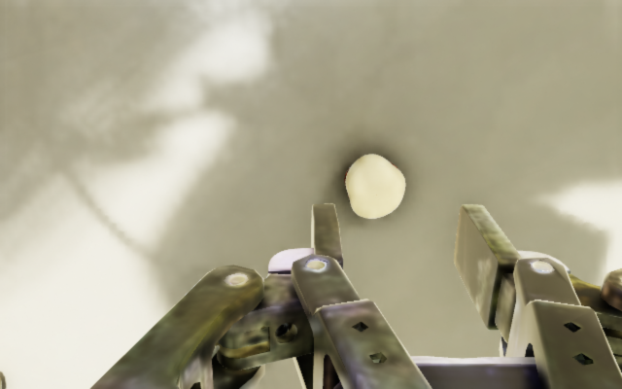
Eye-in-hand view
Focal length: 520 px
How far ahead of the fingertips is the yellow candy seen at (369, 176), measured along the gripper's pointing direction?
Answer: ~3.1 cm
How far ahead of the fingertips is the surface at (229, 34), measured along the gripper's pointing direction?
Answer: ~4.2 cm
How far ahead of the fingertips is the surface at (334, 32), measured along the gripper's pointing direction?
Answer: ~4.2 cm
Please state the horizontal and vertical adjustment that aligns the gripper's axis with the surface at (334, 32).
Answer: 1.8 cm left; 5.9 cm up
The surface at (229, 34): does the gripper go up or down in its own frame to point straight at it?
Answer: Up
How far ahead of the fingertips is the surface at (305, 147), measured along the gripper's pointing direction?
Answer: ~4.2 cm
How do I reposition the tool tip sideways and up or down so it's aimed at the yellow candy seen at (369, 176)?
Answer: 0.5 cm left; 0.8 cm up
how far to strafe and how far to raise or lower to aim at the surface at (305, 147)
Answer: 2.9 cm left; 1.6 cm up
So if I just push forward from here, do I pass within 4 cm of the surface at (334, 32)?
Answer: No
